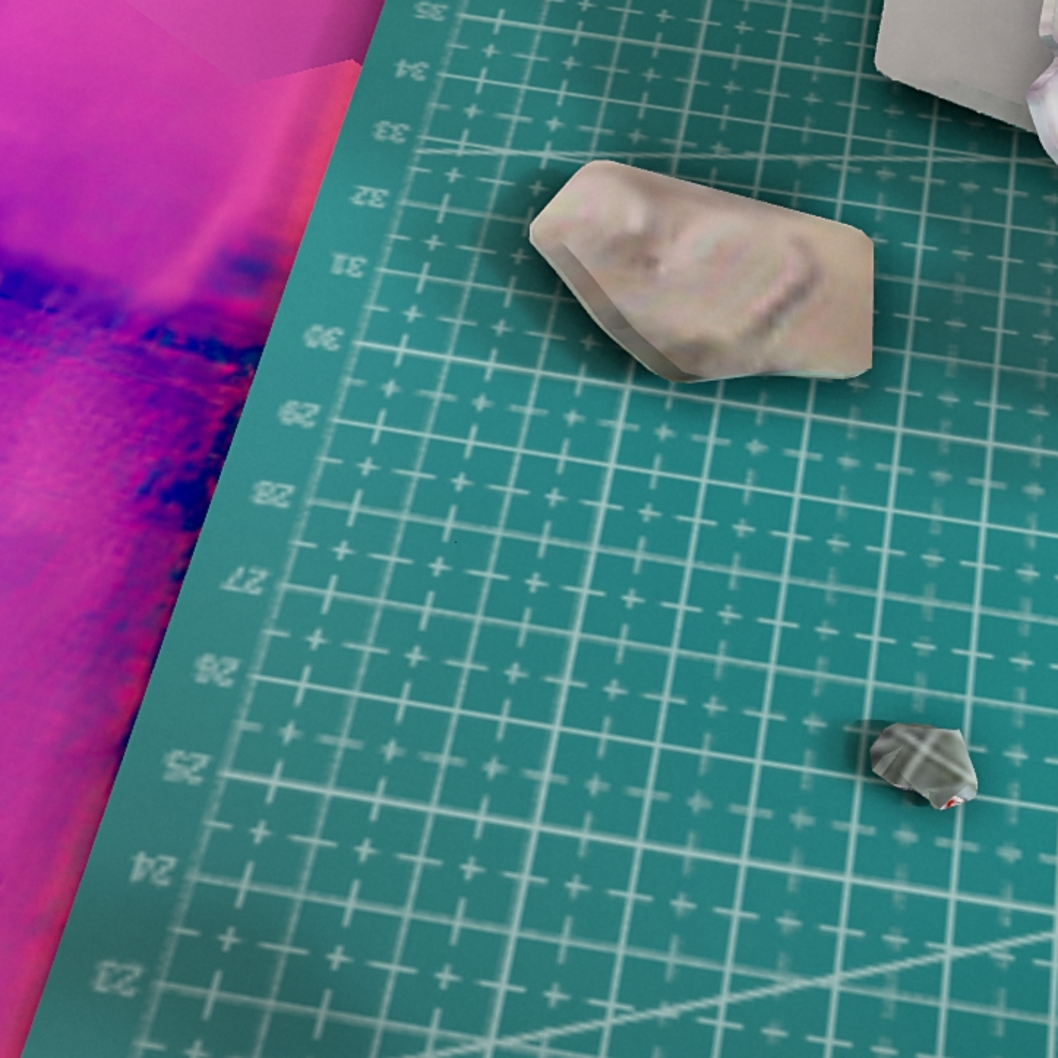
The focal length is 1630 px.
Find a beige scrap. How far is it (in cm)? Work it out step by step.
Pixel: (774, 286)
Edge pixels: (529, 240), (871, 332)
Size in the image = √((871 − 529)² + (332 − 240)²) = 354 px
True size ≈ 3.9 cm
Distance from the camera = focal length × true size / size in the image = 1630 × 3.9 / 354 = 18.0 cm
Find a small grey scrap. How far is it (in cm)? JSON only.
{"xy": [905, 757], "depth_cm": 15.7}
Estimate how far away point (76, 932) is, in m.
0.147
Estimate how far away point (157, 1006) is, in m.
0.145
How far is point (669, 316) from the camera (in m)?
0.172
